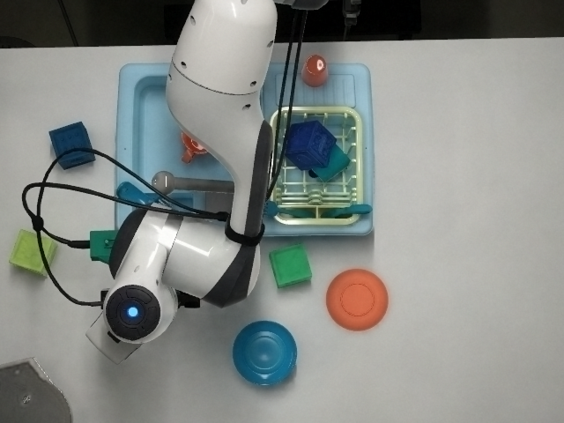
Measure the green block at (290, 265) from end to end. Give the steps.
True size ≈ 5.8 cm
Edge pixels: (285, 247), (295, 283)
Size in the image = √((295 - 285)² + (283 - 247)²) = 37 px
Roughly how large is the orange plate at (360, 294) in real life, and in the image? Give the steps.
True size ≈ 9.7 cm
Edge pixels: (357, 269), (357, 331)
Size in the image = 331 - 269 = 62 px
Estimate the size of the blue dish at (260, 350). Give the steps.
True size ≈ 9.8 cm
Edge pixels: (264, 320), (264, 385)
Size in the image = 385 - 320 = 65 px
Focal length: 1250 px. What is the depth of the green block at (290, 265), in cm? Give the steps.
Depth = focal length · true size / size in the image = 1250 · 5.8 / 37 = 195.9 cm
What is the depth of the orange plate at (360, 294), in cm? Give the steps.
Depth = focal length · true size / size in the image = 1250 · 9.7 / 62 = 195.6 cm
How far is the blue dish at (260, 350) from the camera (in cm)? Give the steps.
Depth = focal length · true size / size in the image = 1250 · 9.8 / 65 = 188.5 cm
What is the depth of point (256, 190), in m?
1.50
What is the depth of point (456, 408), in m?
1.93
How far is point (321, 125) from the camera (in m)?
1.90
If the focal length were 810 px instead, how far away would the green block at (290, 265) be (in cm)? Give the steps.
Depth = focal length · true size / size in the image = 810 · 5.8 / 37 = 127.0 cm
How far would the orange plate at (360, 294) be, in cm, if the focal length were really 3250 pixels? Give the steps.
Depth = focal length · true size / size in the image = 3250 · 9.7 / 62 = 508.5 cm
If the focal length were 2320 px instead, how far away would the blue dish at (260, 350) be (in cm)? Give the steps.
Depth = focal length · true size / size in the image = 2320 · 9.8 / 65 = 349.8 cm
